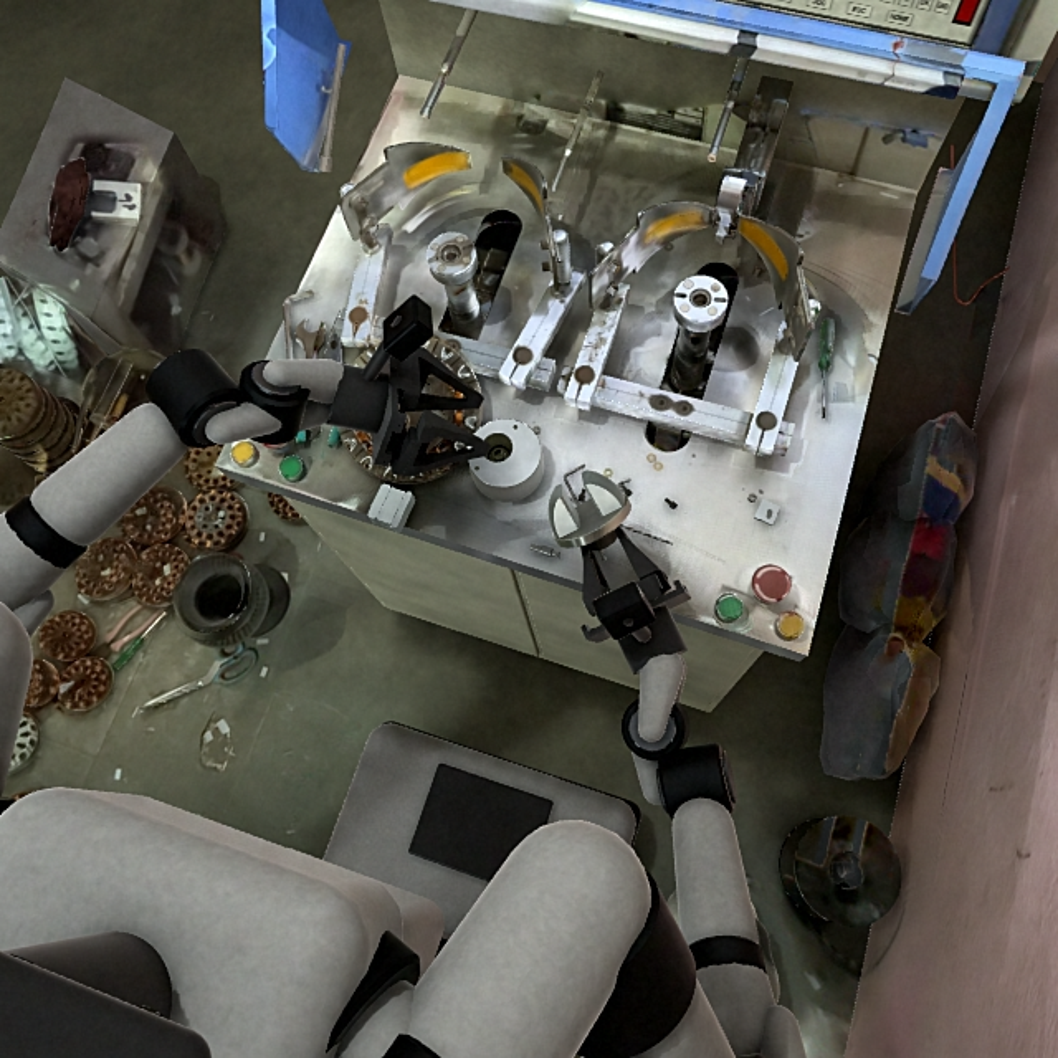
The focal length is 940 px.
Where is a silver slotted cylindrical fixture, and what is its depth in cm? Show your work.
Location: (567, 534)
Endpoints: (567, 548), (604, 476)
Apparent size = sqrt((604 - 567)**2 + (548 - 476)**2) = 81 px
True size ~ 7.6 cm
Depth = focal length * true size / apparent size = 940 * 7.6 / 81 = 88.2 cm
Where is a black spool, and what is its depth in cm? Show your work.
Location: (815, 865)
Endpoints: (779, 871), (900, 871)
Apparent size = 900 - 779 = 121 px
True size ~ 21.3 cm
Depth = focal length * true size / apparent size = 940 * 21.3 / 121 = 165.5 cm
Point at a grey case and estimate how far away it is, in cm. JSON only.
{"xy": [131, 179], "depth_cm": 186.2}
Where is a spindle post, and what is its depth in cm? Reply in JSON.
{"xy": [696, 296], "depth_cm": 98.0}
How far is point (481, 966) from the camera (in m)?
0.447
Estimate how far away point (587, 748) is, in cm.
174.7
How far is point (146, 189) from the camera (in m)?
1.858
